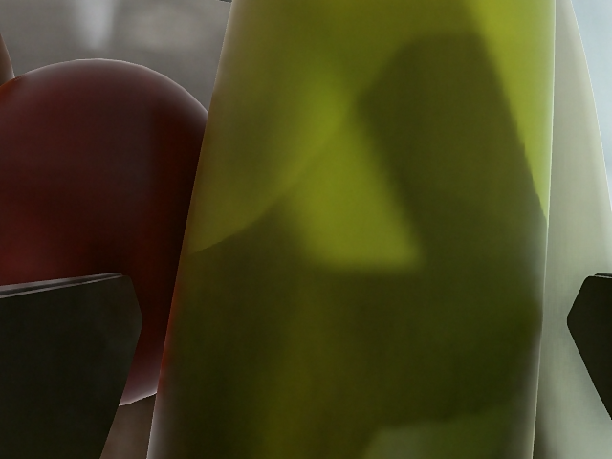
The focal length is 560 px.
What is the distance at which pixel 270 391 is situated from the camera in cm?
7.2

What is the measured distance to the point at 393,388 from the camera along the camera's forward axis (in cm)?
7.0

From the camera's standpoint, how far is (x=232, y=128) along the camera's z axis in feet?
0.286

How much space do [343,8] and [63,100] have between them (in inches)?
2.69

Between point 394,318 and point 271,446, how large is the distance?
23 mm

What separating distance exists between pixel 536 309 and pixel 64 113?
0.323 feet

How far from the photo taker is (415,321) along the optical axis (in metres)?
0.072

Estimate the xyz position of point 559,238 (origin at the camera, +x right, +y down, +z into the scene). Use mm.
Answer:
(52, 2, 114)

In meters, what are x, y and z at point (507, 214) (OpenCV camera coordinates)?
(0.029, -0.002, 0.080)

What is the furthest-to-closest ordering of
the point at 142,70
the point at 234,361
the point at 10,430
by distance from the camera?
the point at 142,70 → the point at 234,361 → the point at 10,430

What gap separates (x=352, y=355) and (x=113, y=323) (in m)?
0.036

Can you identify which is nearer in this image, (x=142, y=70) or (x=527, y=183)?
(x=527, y=183)

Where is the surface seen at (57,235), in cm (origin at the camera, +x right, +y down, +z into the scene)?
(-4.8, 0.1, 10.9)

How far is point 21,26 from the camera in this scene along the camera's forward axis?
0.210m

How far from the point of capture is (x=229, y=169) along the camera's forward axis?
0.279 feet

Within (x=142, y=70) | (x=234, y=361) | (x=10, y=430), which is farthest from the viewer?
(x=142, y=70)

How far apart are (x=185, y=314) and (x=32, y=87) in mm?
72

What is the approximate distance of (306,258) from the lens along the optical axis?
0.074m

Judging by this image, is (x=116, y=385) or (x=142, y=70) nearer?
(x=116, y=385)

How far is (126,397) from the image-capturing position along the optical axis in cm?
12.8

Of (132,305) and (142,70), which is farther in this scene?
(142,70)

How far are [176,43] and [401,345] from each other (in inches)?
7.31

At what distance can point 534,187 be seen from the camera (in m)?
0.085

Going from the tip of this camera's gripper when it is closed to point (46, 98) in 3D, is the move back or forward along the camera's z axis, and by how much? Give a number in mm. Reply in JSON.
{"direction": "forward", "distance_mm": 27}

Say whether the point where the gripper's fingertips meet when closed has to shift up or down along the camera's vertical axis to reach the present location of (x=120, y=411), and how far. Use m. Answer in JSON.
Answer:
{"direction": "down", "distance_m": 0.041}

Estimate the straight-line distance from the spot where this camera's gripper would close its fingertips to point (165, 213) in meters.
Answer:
0.047

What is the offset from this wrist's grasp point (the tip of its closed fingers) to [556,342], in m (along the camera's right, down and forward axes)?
(0.039, 0.010, 0.013)
